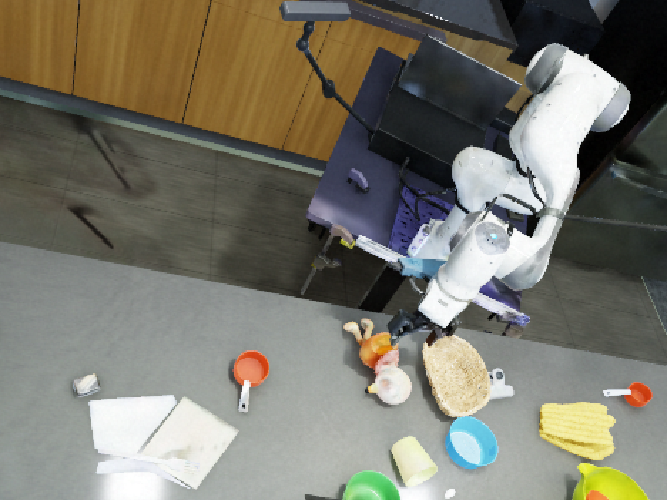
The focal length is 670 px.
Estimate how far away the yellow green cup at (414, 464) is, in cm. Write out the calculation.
Real span ≈ 10.5 cm
Endpoints: (402, 438), (423, 481)
Span in pixels = √((423 - 402)² + (481 - 438)²) = 48 px
Depth = focal length × real span / span in pixels = 670 × 10.5 / 48 = 146.6 cm
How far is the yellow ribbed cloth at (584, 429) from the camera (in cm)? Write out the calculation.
Real span ≈ 16.7 cm
Endpoints: (540, 428), (609, 431)
Span in pixels = √((609 - 540)² + (431 - 428)²) = 69 px
Depth = focal length × real span / span in pixels = 670 × 16.7 / 69 = 162.2 cm
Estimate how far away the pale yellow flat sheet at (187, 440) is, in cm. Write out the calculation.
Real span ≈ 12.3 cm
Endpoints: (164, 423), (215, 461)
Span in pixels = √((215 - 164)² + (461 - 423)²) = 64 px
Depth = focal length × real span / span in pixels = 670 × 12.3 / 64 = 128.8 cm
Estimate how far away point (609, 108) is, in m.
1.331
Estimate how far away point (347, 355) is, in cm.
154.2
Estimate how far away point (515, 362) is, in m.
1.728
